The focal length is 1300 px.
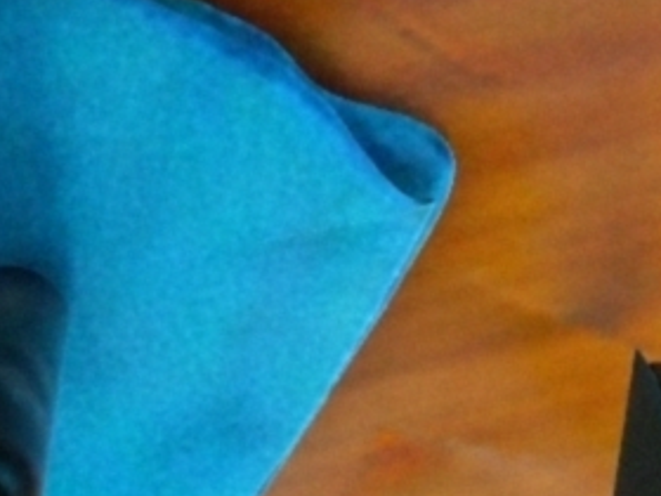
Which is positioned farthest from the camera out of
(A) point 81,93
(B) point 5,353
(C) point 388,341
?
(C) point 388,341

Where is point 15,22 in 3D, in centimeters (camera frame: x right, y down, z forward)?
(-4.0, -2.9, 16.3)

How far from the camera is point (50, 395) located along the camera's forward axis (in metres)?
0.149

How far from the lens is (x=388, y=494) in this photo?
0.677 feet

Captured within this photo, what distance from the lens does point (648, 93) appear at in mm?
187

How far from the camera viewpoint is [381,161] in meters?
0.180

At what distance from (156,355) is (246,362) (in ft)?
0.042

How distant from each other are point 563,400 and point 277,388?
0.046m

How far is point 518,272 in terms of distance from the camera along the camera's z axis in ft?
0.640

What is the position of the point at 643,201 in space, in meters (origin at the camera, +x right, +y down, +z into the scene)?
(0.046, -0.007, 0.193)

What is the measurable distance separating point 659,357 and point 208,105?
0.083m

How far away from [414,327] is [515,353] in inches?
0.66

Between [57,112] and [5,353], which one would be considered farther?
[57,112]

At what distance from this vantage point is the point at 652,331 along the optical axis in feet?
0.662

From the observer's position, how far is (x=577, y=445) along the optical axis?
20.8 cm

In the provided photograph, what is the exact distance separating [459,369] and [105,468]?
0.181 feet

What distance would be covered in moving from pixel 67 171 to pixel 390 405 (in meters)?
0.063

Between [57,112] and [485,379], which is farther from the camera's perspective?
[485,379]

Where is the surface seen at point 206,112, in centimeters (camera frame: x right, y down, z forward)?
(-1.6, -1.8, 17.0)

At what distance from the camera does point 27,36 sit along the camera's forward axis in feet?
0.539

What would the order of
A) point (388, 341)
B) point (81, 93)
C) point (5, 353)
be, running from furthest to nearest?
point (388, 341)
point (81, 93)
point (5, 353)

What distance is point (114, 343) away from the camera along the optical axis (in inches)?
7.22

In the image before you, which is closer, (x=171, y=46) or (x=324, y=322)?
(x=171, y=46)
